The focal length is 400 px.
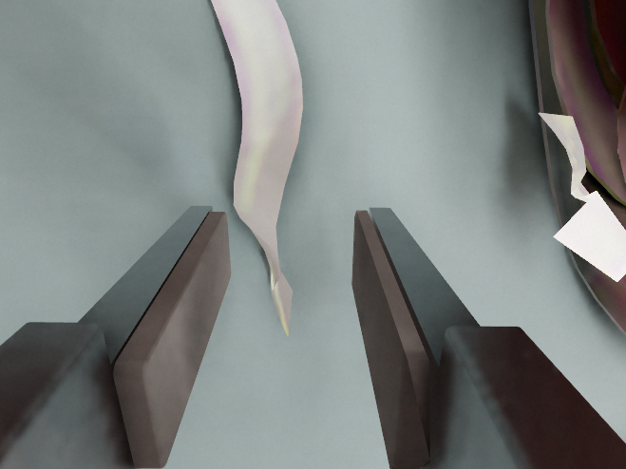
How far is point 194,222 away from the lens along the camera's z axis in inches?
2.67

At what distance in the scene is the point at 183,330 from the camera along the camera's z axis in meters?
0.049

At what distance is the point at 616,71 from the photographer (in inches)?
3.39

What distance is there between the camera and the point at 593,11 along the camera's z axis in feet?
0.266

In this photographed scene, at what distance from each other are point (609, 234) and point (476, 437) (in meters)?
0.090

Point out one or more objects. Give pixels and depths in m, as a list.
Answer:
- short white strip (615,251): 0.096 m
- wavy white strip (261,156): 0.086 m

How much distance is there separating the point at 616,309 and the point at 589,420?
124 mm

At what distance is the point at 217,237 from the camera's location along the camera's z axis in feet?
0.219

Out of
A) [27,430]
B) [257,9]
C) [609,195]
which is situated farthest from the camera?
[609,195]

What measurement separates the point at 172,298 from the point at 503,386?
36 millimetres

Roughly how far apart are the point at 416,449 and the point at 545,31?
0.323ft

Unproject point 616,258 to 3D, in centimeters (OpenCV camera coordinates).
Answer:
(7.3, 0.6, 9.7)

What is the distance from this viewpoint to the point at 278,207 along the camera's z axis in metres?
0.093

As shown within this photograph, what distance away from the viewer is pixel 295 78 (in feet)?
0.275

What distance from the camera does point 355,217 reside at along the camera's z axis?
7.4 cm

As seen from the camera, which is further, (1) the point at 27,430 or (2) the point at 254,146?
(2) the point at 254,146

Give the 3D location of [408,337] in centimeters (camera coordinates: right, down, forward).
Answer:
(1.0, 1.0, 4.0)

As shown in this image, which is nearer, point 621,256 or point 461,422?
point 461,422
